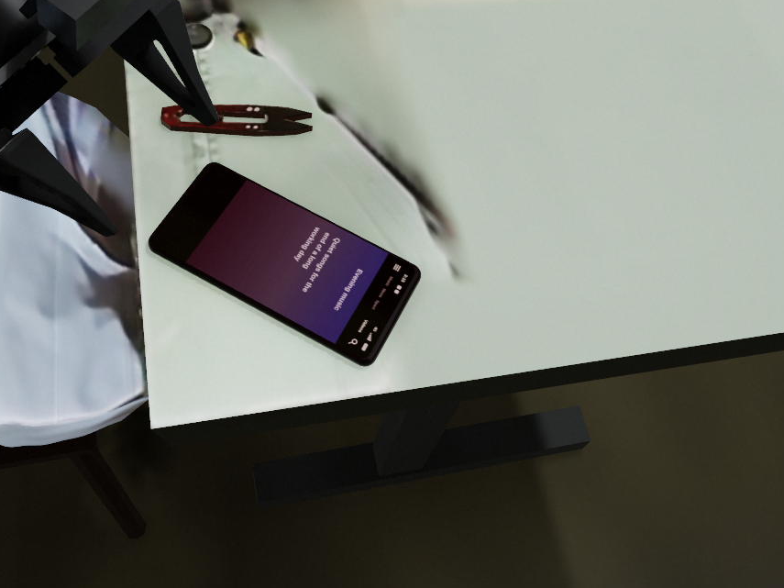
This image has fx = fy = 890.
Can you tell me whether the thread snips or the stool near (82,453) is closer to the camera?
Answer:
thread snips
Before I go further, how long is the smartphone (mm)? Number only.
Answer:
160
Determine the distance from the thread snips near (281,120) to the stool near (82,453). (Unit: mm) Number only.
Answer:
411
